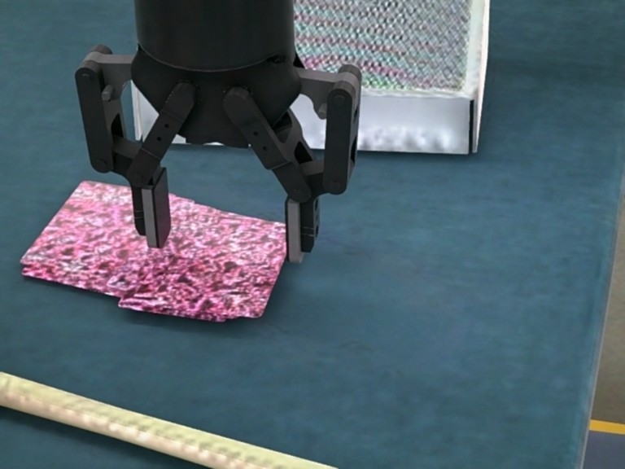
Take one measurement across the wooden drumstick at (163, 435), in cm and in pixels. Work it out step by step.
Physical size ≈ 1.4 cm
Opposite edges: (159, 451), (168, 421)
Apparent size = √((168 − 159)² + (451 − 421)²) = 31 px
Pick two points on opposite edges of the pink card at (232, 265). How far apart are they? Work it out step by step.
Physical size ≈ 5.6 cm
Opposite edges: (172, 259), (279, 271)
Apparent size = √((279 − 172)² + (271 − 259)²) = 108 px
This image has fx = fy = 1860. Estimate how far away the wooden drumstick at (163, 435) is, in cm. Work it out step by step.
Distance from the camera = focal length × physical size / apparent size = 1860 × 1.4 / 31 = 84.0 cm
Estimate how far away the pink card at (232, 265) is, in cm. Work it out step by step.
Distance from the camera = focal length × physical size / apparent size = 1860 × 5.6 / 108 = 96.4 cm
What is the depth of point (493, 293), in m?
0.953
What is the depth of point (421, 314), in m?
0.939
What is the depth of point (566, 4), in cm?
122.4
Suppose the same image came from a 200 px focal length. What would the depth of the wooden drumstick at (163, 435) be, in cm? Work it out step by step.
Distance from the camera = focal length × physical size / apparent size = 200 × 1.4 / 31 = 9.0 cm
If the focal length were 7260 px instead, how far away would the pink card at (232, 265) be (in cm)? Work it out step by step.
Distance from the camera = focal length × physical size / apparent size = 7260 × 5.6 / 108 = 376.4 cm
